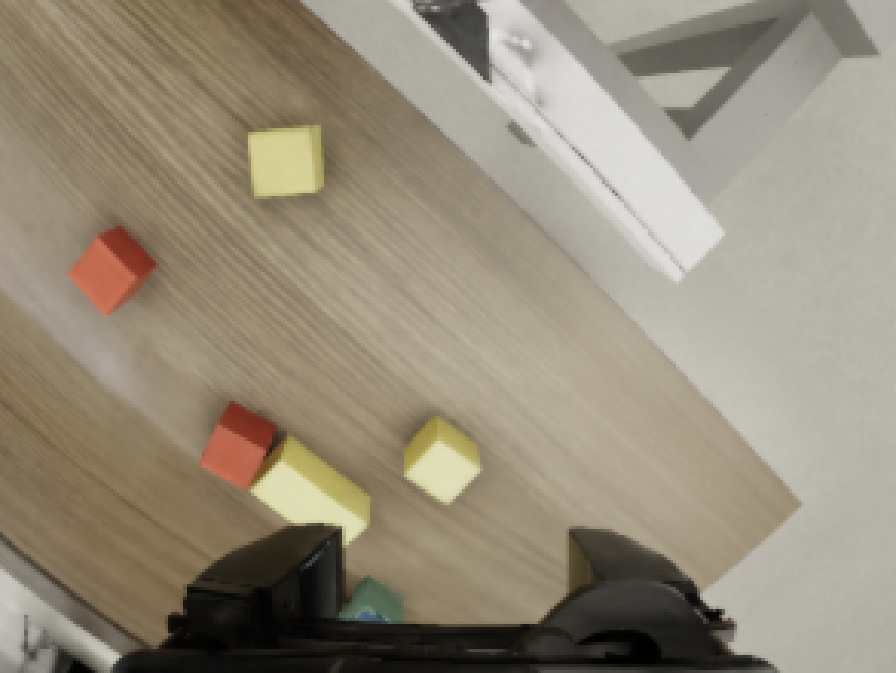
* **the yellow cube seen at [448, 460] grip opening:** 3.6 cm
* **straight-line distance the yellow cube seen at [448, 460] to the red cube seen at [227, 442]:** 11.2 cm
